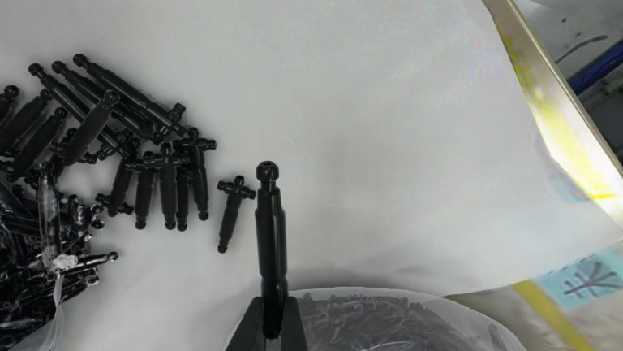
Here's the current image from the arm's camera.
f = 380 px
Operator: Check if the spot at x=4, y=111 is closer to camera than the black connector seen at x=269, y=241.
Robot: no
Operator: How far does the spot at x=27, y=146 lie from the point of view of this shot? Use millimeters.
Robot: around 196mm
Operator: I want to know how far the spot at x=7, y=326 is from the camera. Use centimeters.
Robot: around 23.5cm
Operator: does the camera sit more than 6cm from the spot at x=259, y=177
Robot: yes
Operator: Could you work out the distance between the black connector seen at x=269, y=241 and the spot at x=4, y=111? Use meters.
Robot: around 0.172m
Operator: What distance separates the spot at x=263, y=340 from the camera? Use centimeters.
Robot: around 11.4cm
